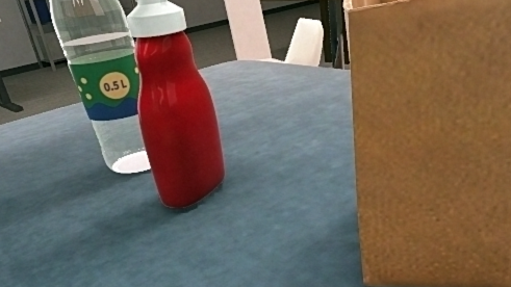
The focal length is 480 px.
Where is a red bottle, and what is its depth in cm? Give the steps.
Pixel: (165, 127)
Edge pixels: (161, 35), (194, 203)
Size in the image = sqrt((194 - 161)^2 + (203 - 35)^2) = 171 px
Real size ≈ 13.5 cm
Depth = focal length * real size / size in the image = 480 * 13.5 / 171 = 37.9 cm
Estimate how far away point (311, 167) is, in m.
0.452
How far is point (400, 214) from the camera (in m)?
0.257
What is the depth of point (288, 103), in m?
0.655
